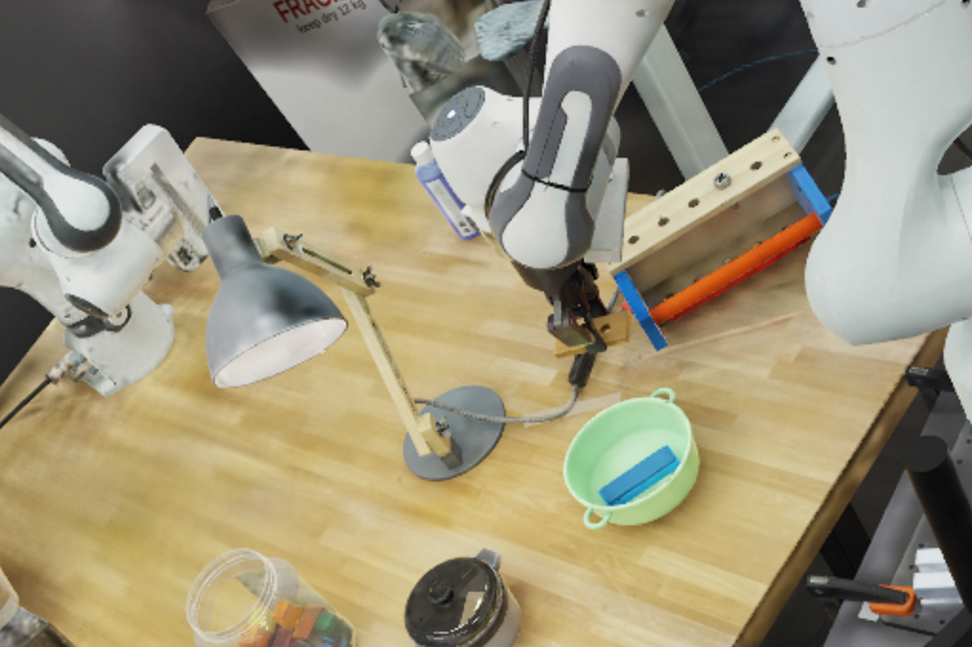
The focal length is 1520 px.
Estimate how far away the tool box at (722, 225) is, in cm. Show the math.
Actual size ≈ 25.0 cm
Opposite edges: (624, 298), (804, 166)
Size in pixels = √((804 − 624)² + (298 − 166)²) = 223 px
Depth = focal length × actual size ÷ size in pixels = 1520 × 25.0 ÷ 223 = 170.4 cm
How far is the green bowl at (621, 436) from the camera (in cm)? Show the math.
Actual size ≈ 15.5 cm
Opposite edges: (567, 484), (693, 442)
Size in pixels = √((693 − 567)² + (484 − 442)²) = 133 px
Depth = focal length × actual size ÷ size in pixels = 1520 × 15.5 ÷ 133 = 177.1 cm
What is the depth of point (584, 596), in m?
1.71
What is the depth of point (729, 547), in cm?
164.3
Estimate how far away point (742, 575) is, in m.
1.61
